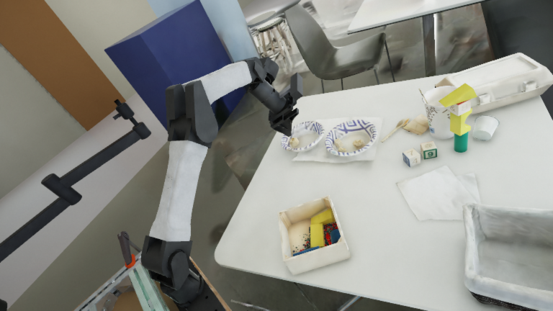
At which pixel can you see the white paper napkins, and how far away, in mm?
(437, 198), 597 mm

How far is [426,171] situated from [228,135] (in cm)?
226.0

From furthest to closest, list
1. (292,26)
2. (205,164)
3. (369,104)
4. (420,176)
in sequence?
(205,164)
(292,26)
(369,104)
(420,176)

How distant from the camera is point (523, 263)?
45.0 cm

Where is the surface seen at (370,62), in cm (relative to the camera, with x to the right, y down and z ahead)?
(59.7, -58.8, 173.1)

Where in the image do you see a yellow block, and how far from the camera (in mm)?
(456, 123), 613 mm

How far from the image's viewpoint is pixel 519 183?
55.6 centimetres

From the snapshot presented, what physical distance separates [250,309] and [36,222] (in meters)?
0.991

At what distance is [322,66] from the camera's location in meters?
1.948

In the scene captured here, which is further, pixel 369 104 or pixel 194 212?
pixel 194 212

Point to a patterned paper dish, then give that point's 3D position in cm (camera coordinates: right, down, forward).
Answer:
(347, 130), at (22.3, -7.8, 85.9)

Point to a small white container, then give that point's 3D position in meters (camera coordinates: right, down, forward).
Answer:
[488,125], at (0.500, -0.070, 0.643)

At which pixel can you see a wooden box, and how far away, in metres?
(298,215), 0.670 metres

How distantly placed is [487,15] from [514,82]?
4.498 feet

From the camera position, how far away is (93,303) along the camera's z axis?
678 millimetres

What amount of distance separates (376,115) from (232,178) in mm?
1493

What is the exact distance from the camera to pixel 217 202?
6.661 ft

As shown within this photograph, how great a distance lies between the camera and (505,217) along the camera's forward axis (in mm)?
455

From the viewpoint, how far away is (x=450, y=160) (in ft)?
2.159

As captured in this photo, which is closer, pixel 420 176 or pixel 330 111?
pixel 420 176

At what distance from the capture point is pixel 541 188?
53.3cm

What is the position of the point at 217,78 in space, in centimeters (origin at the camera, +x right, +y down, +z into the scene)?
(-13.2, -17.3, 61.4)
